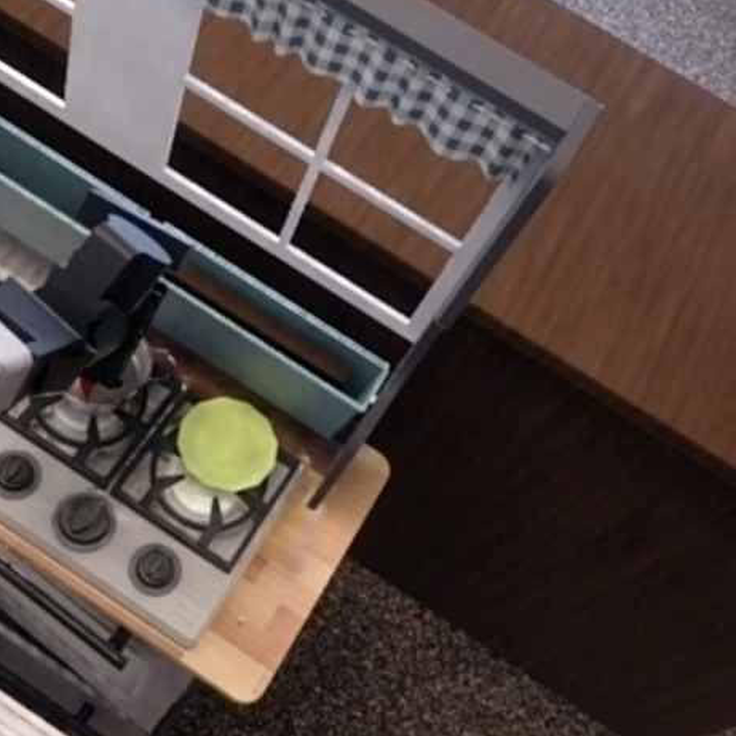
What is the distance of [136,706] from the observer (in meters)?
1.194

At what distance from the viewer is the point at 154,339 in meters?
1.102

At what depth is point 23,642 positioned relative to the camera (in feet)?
4.122

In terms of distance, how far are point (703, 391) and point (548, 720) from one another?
2.343 feet

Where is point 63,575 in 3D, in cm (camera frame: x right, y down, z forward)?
(-27.7, 18.8, 96.1)

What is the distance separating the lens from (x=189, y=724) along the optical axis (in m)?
1.449

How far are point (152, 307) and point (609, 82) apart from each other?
0.667 metres

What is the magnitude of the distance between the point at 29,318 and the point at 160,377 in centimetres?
32.8

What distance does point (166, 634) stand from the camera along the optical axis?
3.150 feet

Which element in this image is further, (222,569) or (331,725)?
(331,725)

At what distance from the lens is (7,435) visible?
99.2 centimetres

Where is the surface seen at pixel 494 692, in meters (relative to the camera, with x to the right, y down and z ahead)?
(0.178, 0.469, 1.608)

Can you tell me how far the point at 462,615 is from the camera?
1594 mm

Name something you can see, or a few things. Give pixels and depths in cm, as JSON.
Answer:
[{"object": "yellow green plate", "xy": [227, 443], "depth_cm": 103.4}]

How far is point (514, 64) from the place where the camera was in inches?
26.51

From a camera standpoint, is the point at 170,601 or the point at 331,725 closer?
the point at 170,601

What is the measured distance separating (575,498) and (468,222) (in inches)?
13.78
